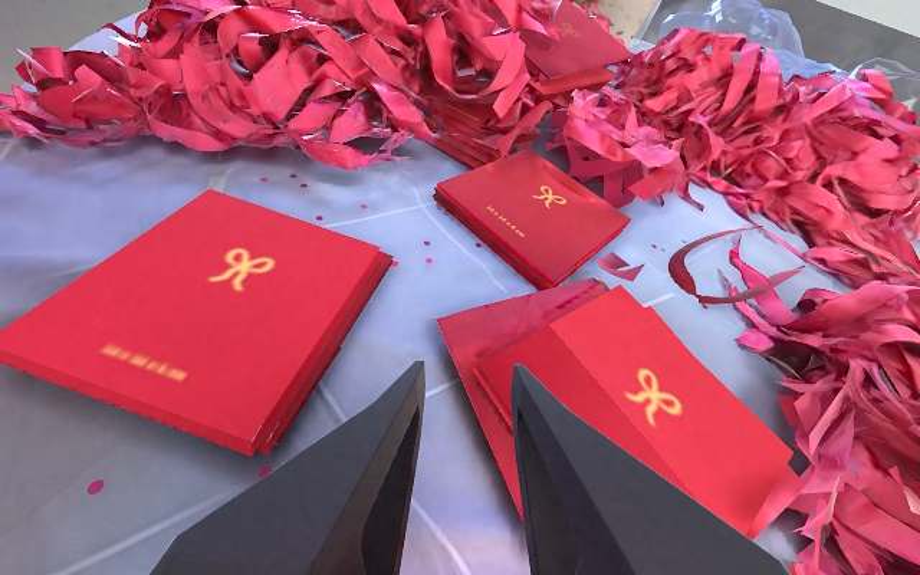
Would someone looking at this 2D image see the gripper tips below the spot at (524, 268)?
Yes.
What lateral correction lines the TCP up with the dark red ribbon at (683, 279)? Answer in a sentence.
I need to move sideways to line up with the dark red ribbon at (683, 279), and the move is 204 mm right.
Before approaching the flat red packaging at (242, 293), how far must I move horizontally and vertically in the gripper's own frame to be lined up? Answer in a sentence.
The alignment correction needed for the flat red packaging at (242, 293) in the gripper's frame is 133 mm left and 12 mm down.
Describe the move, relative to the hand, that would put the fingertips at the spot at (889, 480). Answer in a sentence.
The hand-frame displacement from the fingertips to the spot at (889, 480) is 247 mm right, 109 mm down and 40 mm forward.
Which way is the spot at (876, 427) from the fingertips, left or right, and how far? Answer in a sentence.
The arm's lateral step to align the jaws with the spot at (876, 427) is 264 mm right.
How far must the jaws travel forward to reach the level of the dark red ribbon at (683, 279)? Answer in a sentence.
The axial distance from the jaws to the dark red ribbon at (683, 279) is 200 mm.
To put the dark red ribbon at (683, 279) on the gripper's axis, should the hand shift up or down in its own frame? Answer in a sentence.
To aim directly at the dark red ribbon at (683, 279), the end effector must shift, in its own frame, down.
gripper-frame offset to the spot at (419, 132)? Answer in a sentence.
Using the gripper's own axes, the move from the fingertips to the spot at (419, 132) is 50 mm left, 69 mm up and 264 mm forward.
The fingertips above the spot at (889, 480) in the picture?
Yes.
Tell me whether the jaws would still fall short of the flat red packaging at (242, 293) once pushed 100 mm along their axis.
no
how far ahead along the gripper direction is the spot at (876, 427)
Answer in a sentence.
Depth-wise, along the approach, the spot at (876, 427) lies in front of the fingers by 68 mm.
